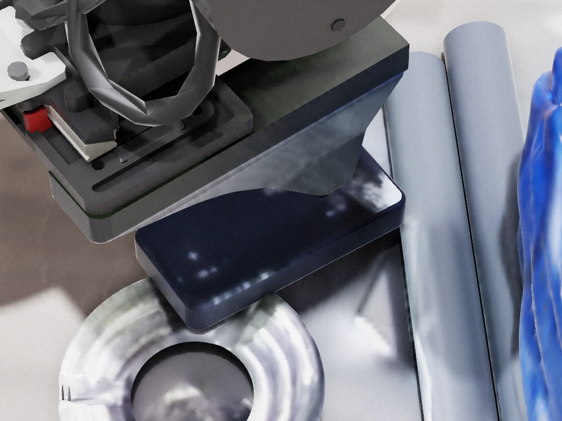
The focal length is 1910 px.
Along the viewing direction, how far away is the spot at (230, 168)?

49.4 cm

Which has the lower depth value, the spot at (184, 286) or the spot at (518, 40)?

The spot at (184, 286)

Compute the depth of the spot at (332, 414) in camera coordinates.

63.8 cm

